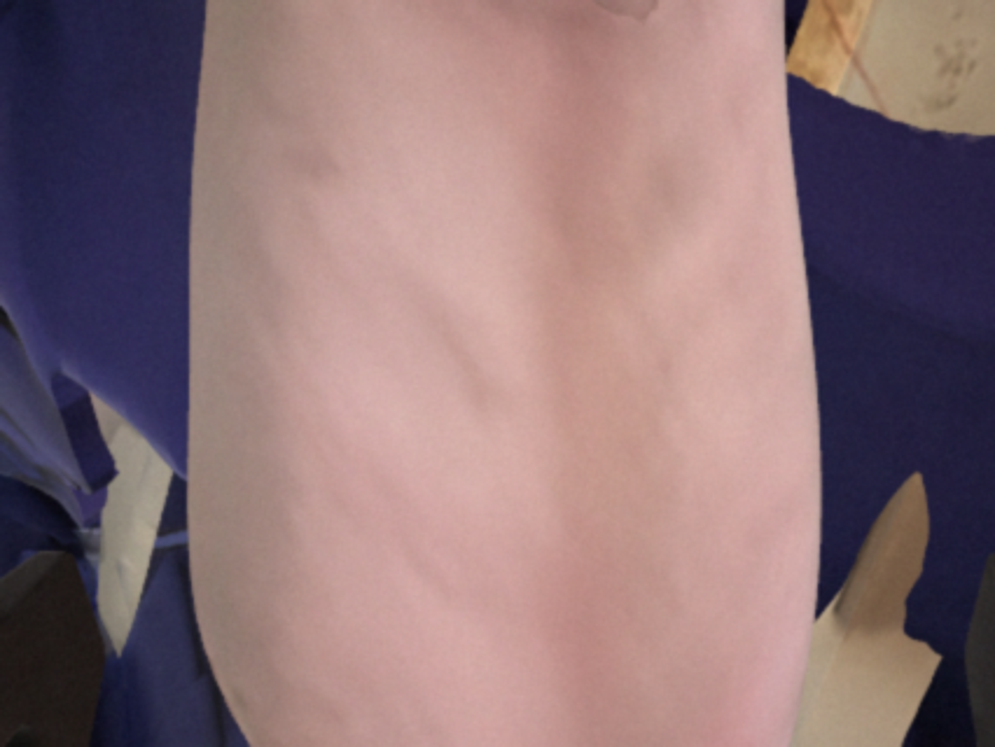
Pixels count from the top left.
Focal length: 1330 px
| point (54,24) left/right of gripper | left |
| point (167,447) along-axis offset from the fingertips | 10.9 cm |
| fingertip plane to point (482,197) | 1.2 cm |
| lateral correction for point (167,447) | left |
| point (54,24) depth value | 28.8 cm |
